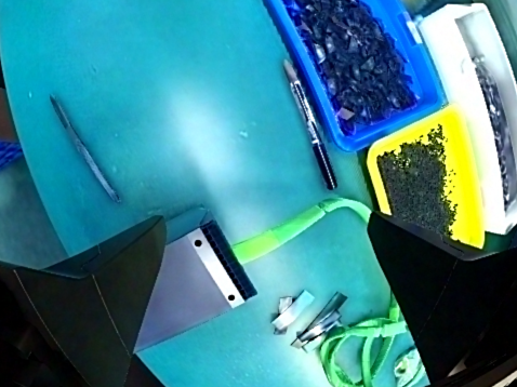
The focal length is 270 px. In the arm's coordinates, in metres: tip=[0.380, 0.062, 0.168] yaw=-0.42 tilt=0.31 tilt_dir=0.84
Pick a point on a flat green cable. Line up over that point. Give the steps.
Flat green cable: at (344, 386)
Going straight down, the gripper lands at: (237, 186)
Offset right in the picture ≈ 0.133 m
Offset up in the picture ≈ -0.270 m
Picture right, in the arm's axes = (cos(yaw), sin(yaw)) = (cos(-0.42), sin(-0.42)) = (0.913, -0.408)
Picture up, in the arm's axes = (-sin(yaw), cos(yaw)) = (0.408, 0.913)
Move = offset right × picture right + offset up × picture up = 0.133 × (0.913, -0.408) + (-0.270) × (0.408, 0.913) = (0.011, -0.301) m
New position = tip + move = (0.380, 0.062) + (0.011, -0.301) = (0.391, -0.239) m
Length of the move = √(0.011² + (-0.301)²) = 0.301 m
Lined up before the move (within 0.02 m)? 0.301 ≥ 0.02, so no
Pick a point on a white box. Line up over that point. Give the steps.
White box: at (460, 38)
Going straight down, the gripper lands at: (237, 186)
Offset right in the picture ≈ 0.276 m
Offset up in the picture ≈ 0.184 m
Picture right, in the arm's axes = (cos(yaw), sin(yaw)) = (cos(-0.42), sin(-0.42)) = (0.913, -0.408)
Picture up, in the arm's axes = (-sin(yaw), cos(yaw)) = (0.408, 0.913)
Move = offset right × picture right + offset up × picture up = 0.276 × (0.913, -0.408) + 0.184 × (0.408, 0.913) = (0.327, 0.055) m
New position = tip + move = (0.380, 0.062) + (0.327, 0.055) = (0.707, 0.117) m
Length of the move = √(0.327² + 0.055²) = 0.332 m
Lined up before the move (within 0.02 m)? 0.332 ≥ 0.02, so no
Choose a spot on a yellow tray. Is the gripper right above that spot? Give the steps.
Yellow tray: at (460, 154)
Going straight down, the gripper lands at: (237, 186)
Offset right in the picture ≈ 0.310 m
Offset up in the picture ≈ 0.037 m
Picture right, in the arm's axes = (cos(yaw), sin(yaw)) = (cos(-0.42), sin(-0.42)) = (0.913, -0.408)
Picture up, in the arm's axes = (-sin(yaw), cos(yaw)) = (0.408, 0.913)
Move = offset right × picture right + offset up × picture up = 0.310 × (0.913, -0.408) + 0.037 × (0.408, 0.913) = (0.298, -0.093) m
New position = tip + move = (0.380, 0.062) + (0.298, -0.093) = (0.678, -0.031) m
Length of the move = √(0.298² + (-0.093)²) = 0.312 m
Lined up (within 0.02 m)? 0.312 ≥ 0.02, so no
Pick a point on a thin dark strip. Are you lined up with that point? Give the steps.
Thin dark strip: at (80, 147)
Going straight down, the gripper lands at: (237, 186)
Offset right in the picture ≈ -0.169 m
Offset up in the picture ≈ 0.044 m
Picture right, in the arm's axes = (cos(yaw), sin(yaw)) = (cos(-0.42), sin(-0.42)) = (0.913, -0.408)
Picture up, in the arm's axes = (-sin(yaw), cos(yaw)) = (0.408, 0.913)
Move = offset right × picture right + offset up × picture up = -0.169 × (0.913, -0.408) + 0.044 × (0.408, 0.913) = (-0.136, 0.109) m
New position = tip + move = (0.380, 0.062) + (-0.136, 0.109) = (0.244, 0.171) m
Length of the move = √((-0.136)² + 0.109²) = 0.174 m
Lined up (within 0.02 m)? 0.174 ≥ 0.02, so no
